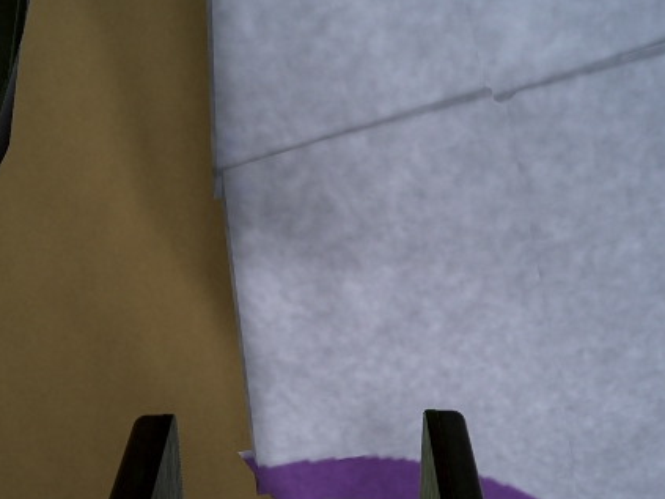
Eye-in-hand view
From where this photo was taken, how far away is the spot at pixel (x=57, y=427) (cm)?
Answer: 29.5
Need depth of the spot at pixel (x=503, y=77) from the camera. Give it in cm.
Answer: 15.3
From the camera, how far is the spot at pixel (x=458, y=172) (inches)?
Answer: 6.4
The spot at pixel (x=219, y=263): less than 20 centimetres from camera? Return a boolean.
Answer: False
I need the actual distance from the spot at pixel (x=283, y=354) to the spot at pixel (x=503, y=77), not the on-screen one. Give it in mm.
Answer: 71
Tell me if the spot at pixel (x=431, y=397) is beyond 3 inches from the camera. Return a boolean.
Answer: True
